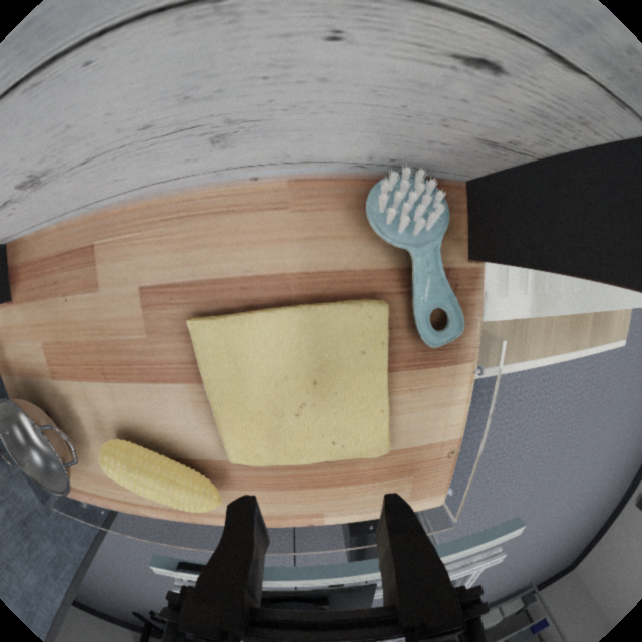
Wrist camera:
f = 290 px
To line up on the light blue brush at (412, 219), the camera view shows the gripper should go up.
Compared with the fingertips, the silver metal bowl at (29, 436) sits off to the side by 272 mm to the left.
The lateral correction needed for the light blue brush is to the right.
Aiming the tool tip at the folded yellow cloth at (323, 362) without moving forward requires 1 mm to the right and 33 mm up.
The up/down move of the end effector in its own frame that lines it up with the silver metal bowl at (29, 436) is 50 mm down.
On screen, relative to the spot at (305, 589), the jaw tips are higher.
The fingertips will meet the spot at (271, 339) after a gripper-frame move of 26 mm to the left, 47 mm up and 76 mm forward.
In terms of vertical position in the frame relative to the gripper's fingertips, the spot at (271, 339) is further up.
